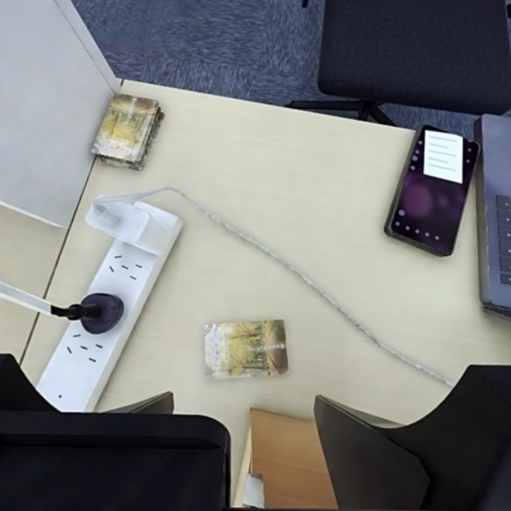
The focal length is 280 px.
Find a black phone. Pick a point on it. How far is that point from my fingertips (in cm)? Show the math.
Where the fingertips would meet: at (244, 400), depth ≈ 14.5 cm
Black phone: at (436, 154), depth ≈ 33.9 cm
Forward = object depth - fingertip depth = 33.9 - 14.5 = 19.4 cm
Right of the fingertips ≈ 22.7 cm
Down from the fingertips ≈ -18.3 cm
Distance = √(forward² + right² + down²) = √(19.4² + 22.7² + (-18.3)²) = 35.0 cm
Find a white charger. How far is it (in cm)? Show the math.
Pixel: (121, 217)
Edge pixels: (122, 240), (136, 207)
Size in the image = √((136 - 122)² + (240 - 207)²) = 36 px
Physical size ≈ 2.9 cm
Depth = focal length · physical size / size in the image = 280 · 2.9 / 36 = 22.6 cm
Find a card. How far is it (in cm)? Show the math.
Pixel: (222, 349)
Edge pixels: (204, 352), (286, 346)
Size in the image = √((286 - 204)² + (352 - 346)²) = 82 px
Physical size ≈ 8.6 cm
Depth = focal length · physical size / size in the image = 280 · 8.6 / 82 = 29.4 cm
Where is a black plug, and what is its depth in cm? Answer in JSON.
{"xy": [101, 318], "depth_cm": 25.1}
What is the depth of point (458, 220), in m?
0.319
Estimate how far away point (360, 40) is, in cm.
73.6
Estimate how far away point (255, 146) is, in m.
0.351
